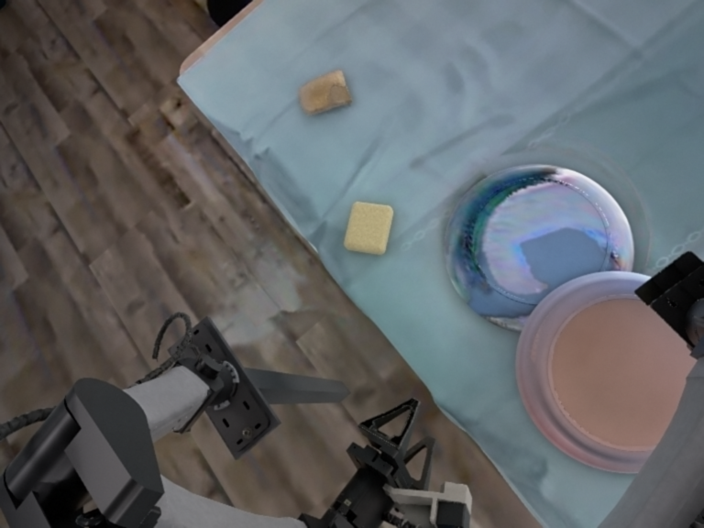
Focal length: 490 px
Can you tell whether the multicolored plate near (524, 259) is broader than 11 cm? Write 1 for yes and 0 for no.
1
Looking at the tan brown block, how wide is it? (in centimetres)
8.5
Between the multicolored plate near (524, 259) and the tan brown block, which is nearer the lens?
multicolored plate
